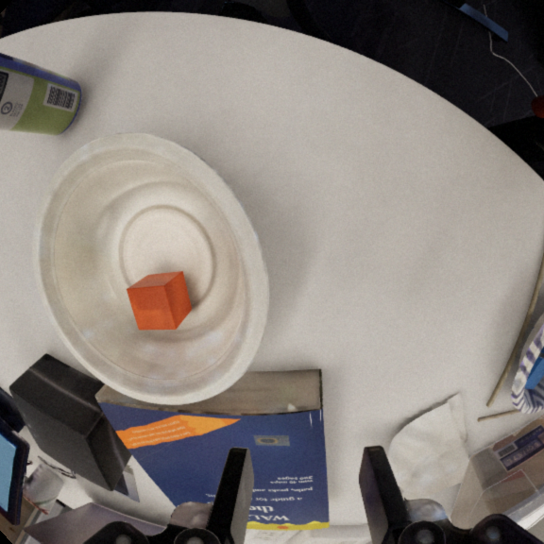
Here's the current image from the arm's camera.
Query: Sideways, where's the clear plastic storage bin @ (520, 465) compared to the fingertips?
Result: 27.2 centimeters to the right.
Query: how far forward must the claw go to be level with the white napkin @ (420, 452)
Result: 12.1 centimeters.
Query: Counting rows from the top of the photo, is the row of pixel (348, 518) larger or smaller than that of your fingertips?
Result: Larger.
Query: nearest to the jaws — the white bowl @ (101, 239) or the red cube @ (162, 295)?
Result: The red cube.
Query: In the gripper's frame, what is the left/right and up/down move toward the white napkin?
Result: 12.6 centimeters to the right, 13.5 centimeters down.
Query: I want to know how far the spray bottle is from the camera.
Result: 10.1 centimeters.
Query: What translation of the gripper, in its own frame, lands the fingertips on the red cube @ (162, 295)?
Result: 8.2 centimeters to the left, 5.1 centimeters up, 6.7 centimeters forward.
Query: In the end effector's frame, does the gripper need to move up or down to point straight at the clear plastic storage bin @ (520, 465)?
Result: Down.
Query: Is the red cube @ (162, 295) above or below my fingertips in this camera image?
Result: Above.
